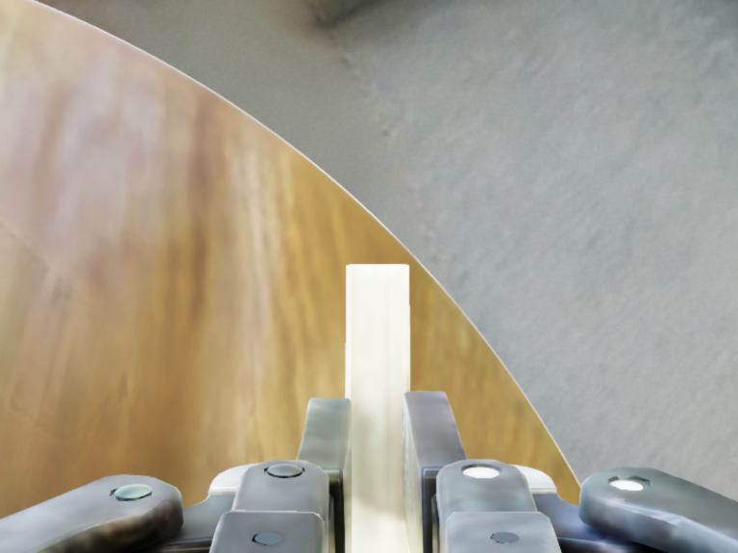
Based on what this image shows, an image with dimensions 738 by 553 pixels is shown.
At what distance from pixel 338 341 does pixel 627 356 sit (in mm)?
778

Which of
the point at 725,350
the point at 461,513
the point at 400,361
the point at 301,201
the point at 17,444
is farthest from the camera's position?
the point at 725,350

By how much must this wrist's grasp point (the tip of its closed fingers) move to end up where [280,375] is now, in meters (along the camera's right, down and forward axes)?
(-0.033, 0.004, 0.210)

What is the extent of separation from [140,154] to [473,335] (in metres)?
0.142

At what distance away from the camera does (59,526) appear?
0.443 ft

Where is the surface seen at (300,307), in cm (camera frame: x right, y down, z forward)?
(-2.5, 1.1, 41.7)

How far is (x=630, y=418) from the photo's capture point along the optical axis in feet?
3.675

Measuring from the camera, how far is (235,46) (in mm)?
1221

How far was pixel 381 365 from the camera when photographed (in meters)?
0.194

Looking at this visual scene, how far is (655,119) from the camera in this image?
1245 millimetres

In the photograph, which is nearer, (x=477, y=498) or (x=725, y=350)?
(x=477, y=498)

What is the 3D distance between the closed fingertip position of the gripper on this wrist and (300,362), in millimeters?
214

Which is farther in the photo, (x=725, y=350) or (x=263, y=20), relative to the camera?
(x=263, y=20)

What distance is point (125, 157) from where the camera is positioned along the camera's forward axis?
433 mm

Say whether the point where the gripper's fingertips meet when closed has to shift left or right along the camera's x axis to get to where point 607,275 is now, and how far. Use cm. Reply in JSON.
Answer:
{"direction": "right", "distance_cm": 24.2}

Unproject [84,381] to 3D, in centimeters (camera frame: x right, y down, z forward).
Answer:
(-9.9, 3.6, 39.8)

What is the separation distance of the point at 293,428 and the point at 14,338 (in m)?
0.102

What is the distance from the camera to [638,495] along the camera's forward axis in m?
0.142

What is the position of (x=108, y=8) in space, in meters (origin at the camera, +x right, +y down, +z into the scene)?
(-0.278, -0.287, 1.227)

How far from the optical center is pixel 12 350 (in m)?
0.400

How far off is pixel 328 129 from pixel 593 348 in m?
0.353

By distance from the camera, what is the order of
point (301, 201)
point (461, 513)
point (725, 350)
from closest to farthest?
point (461, 513), point (301, 201), point (725, 350)

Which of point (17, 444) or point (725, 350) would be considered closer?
point (17, 444)

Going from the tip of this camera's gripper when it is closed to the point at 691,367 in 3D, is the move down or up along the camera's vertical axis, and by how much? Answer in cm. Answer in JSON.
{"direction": "down", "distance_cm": 6.0}

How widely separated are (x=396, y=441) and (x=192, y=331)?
0.224 meters

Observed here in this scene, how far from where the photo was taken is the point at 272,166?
0.438 m

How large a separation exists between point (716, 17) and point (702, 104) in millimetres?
118
